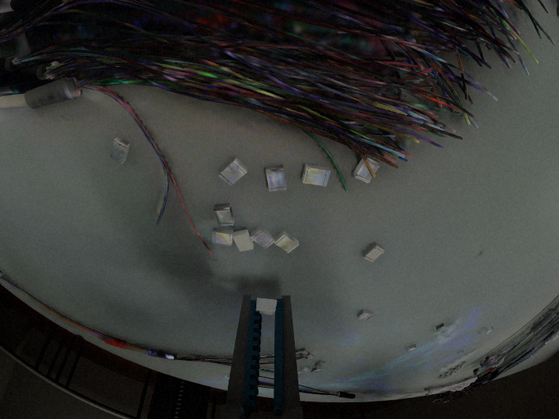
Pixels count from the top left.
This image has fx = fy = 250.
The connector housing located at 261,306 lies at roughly 10.0 cm from the camera.
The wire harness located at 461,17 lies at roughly 4.1 cm from the camera.
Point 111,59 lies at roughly 5.6 cm from the camera.
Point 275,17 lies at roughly 5.5 cm from the camera.
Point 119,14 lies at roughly 5.1 cm from the camera.
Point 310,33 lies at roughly 5.7 cm from the camera.
